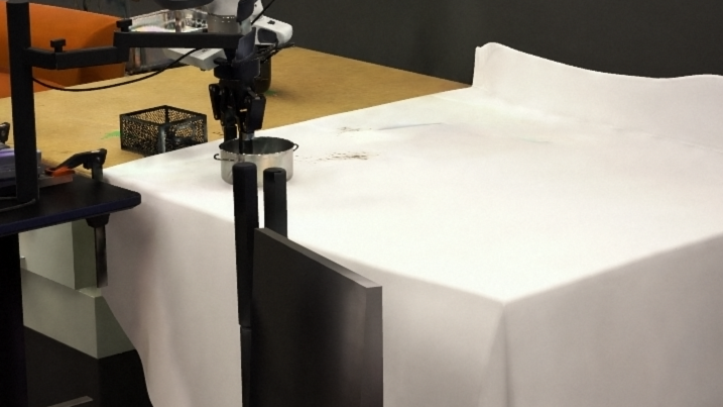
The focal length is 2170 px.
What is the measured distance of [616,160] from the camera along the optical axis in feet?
11.61

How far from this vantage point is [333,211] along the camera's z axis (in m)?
3.26

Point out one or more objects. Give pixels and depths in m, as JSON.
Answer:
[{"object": "black mesh basket", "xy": [174, 140], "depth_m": 3.596}]

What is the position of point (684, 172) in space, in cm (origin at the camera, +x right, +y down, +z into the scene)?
(51.3, -5.0, 346.0)

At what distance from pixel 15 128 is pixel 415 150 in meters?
0.70

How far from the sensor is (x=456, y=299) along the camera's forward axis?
286.7 centimetres

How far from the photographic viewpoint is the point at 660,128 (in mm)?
3685

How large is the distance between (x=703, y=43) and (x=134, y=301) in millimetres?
1065

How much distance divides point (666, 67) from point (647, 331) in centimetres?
90.0

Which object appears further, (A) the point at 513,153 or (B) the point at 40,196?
(A) the point at 513,153

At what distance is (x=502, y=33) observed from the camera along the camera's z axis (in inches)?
160.27

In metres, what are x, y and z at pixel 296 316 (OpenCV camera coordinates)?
(-0.082, 0.143, 2.747)

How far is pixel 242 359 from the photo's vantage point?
297.7 cm

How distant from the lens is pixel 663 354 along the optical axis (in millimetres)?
3016

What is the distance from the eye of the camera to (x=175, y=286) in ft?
10.93

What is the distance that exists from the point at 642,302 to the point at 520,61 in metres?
1.05

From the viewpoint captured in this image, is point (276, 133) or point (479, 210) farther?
point (276, 133)

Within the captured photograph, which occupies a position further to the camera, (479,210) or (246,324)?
(479,210)
